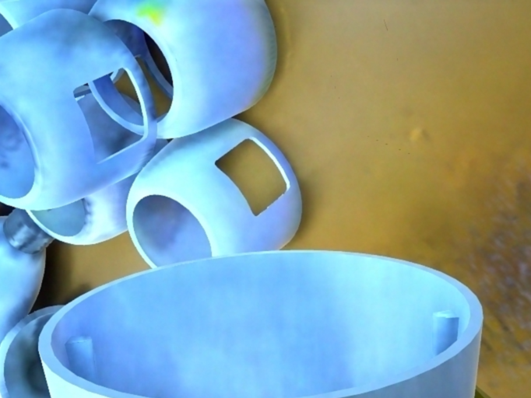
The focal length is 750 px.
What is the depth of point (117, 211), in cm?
32.5
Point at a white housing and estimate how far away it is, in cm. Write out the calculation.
Pixel: (37, 113)
Endpoints: (8, 31), (90, 194)
Apparent span = √((90 - 8)² + (194 - 31)²) = 182 px
Real span ≈ 6.1 cm
Depth = focal length × real span / apparent span = 750 × 6.1 / 182 = 25.1 cm
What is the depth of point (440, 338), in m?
0.12
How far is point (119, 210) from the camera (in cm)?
32.5
